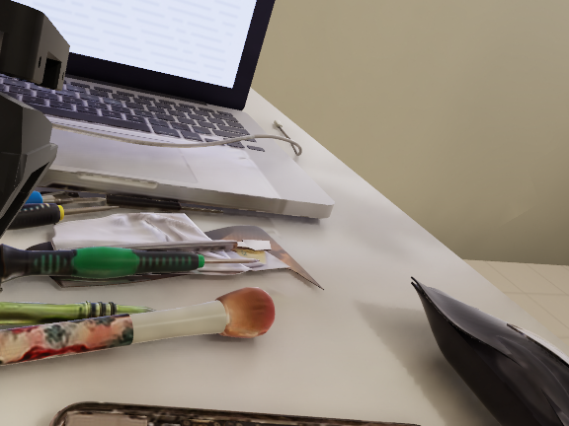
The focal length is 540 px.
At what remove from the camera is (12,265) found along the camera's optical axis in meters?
0.230

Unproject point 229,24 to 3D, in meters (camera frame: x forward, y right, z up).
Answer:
(0.541, -0.055, 0.189)

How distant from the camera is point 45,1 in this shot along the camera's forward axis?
0.474 meters

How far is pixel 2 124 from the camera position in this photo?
101 mm

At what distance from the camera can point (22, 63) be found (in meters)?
0.102

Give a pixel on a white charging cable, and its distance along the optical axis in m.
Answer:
(117, 137), 0.353 m

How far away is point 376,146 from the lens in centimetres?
199.8

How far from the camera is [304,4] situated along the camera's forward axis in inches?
64.24

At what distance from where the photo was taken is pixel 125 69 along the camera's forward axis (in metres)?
0.526

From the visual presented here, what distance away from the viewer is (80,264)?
246mm

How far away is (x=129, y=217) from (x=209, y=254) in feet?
0.172

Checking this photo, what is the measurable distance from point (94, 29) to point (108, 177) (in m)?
0.236

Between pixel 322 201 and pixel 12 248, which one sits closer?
pixel 12 248

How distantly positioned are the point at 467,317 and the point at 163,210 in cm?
19.3

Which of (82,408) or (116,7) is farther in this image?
(116,7)

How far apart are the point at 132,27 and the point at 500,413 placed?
0.446 metres

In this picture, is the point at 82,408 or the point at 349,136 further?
the point at 349,136

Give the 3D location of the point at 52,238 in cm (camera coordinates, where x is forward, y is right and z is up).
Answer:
(27.3, -11.7, -1.3)
